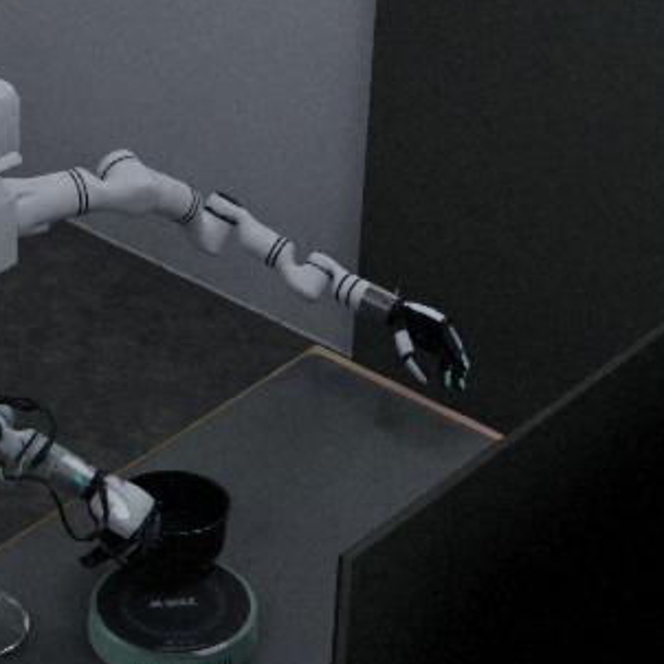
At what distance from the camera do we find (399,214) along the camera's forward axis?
6.135 meters

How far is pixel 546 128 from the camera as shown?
575.7 cm

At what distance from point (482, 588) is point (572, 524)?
0.169 meters

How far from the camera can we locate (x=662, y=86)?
5518mm

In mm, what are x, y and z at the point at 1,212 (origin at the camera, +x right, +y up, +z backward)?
(-561, 203, -4682)

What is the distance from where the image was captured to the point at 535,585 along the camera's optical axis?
3.031 meters

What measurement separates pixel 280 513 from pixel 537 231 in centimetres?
133.6

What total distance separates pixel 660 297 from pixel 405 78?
0.732 meters

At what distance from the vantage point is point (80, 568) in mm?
4623

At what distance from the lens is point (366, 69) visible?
6.118m

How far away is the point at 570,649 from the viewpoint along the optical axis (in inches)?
124.94

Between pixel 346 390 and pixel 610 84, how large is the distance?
0.944m

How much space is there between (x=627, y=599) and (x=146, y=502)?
1240 millimetres

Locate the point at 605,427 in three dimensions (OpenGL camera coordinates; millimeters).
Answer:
(296, -104, -3019)

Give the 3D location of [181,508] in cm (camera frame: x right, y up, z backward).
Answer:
(-25.0, -29.5, -460.5)

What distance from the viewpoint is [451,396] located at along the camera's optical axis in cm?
627.0

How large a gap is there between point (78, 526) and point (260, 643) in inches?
16.92

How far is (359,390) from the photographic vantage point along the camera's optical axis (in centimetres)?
511.3
